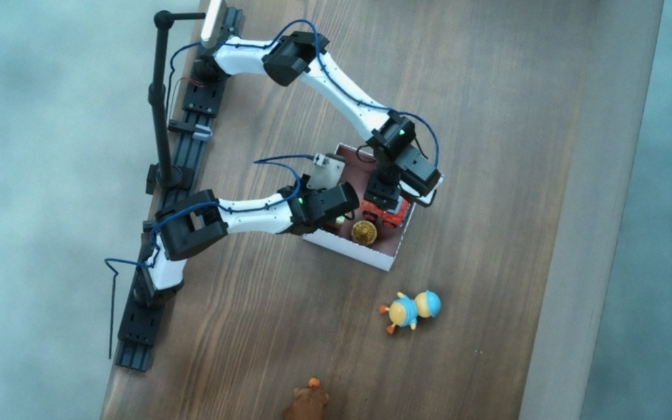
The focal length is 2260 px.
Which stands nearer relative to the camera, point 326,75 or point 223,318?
point 326,75

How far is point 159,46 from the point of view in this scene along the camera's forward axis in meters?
3.852

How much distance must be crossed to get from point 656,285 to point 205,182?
134.3 centimetres

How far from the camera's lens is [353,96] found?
4.232m

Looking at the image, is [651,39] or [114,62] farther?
[114,62]

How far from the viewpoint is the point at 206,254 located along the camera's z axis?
453.7 cm

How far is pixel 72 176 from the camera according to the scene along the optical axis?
17.496ft

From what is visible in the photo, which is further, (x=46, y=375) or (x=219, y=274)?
(x=46, y=375)

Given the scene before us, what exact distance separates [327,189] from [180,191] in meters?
0.340

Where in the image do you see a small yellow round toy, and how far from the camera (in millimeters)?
[365, 231], 4548 millimeters

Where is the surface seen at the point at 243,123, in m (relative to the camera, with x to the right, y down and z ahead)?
(-0.189, -0.178, 4.632)

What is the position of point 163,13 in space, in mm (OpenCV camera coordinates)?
(-286, -326, 3749)

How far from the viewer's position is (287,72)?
4.240 m

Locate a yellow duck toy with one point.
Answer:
[399,308]

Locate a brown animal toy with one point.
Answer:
(311, 399)

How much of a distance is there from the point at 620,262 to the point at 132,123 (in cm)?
121.5

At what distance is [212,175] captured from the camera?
4.590m

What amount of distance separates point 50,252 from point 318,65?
127.6 cm

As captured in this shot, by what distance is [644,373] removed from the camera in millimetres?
5339

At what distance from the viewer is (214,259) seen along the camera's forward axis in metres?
4.535
